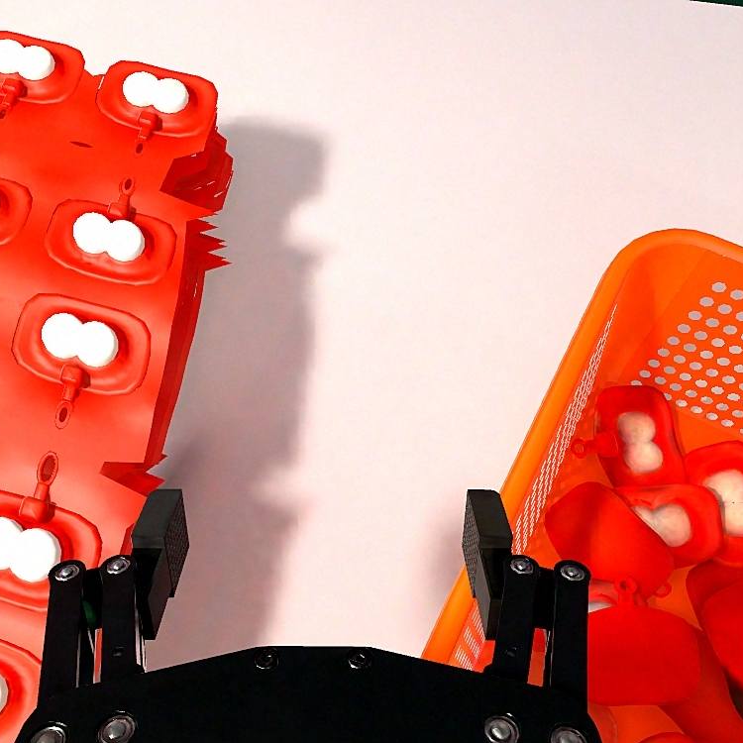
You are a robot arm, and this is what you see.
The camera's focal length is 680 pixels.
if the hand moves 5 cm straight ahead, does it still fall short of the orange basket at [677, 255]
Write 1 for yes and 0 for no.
1
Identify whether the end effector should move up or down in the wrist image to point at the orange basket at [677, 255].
Up.
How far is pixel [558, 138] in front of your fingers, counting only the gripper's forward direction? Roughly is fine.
26 cm.
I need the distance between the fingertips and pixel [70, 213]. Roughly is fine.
17 cm.
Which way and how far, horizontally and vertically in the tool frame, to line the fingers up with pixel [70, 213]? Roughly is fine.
10 cm left, 5 cm up.
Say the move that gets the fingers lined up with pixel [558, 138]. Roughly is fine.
12 cm right, 6 cm up.
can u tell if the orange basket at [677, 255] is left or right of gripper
Right.
